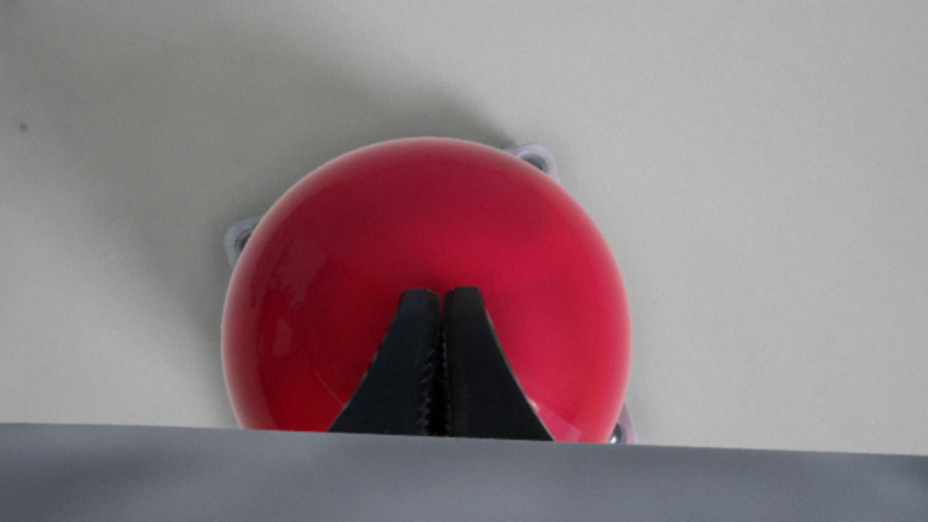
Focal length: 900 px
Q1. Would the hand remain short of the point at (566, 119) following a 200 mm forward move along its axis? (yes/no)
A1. No

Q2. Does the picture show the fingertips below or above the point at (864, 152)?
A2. In the picture, the fingertips are below the point at (864, 152).

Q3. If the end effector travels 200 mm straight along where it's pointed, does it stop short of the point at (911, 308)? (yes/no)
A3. No

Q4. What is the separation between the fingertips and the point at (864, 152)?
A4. 149 mm away.

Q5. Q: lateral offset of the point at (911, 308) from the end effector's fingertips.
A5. Maybe 125 mm to the right.

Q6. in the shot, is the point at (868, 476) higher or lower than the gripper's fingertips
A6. The point at (868, 476) is lower in the shot.

